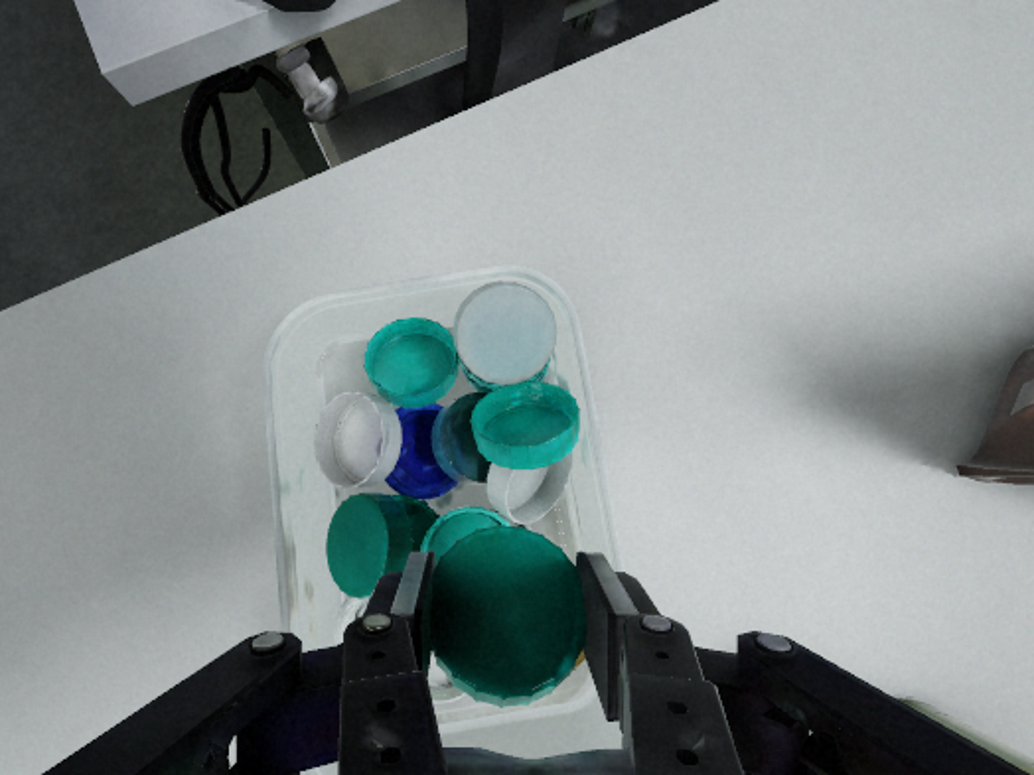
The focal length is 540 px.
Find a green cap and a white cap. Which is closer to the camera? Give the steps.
Green cap: at (533, 438), depth: about 20.4 cm
White cap: at (369, 456), depth: about 22.7 cm
Compare the depths: 20.4 < 22.7
Closer: green cap
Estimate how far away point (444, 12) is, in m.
0.595
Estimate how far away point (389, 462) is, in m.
0.216
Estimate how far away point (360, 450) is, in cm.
23.1
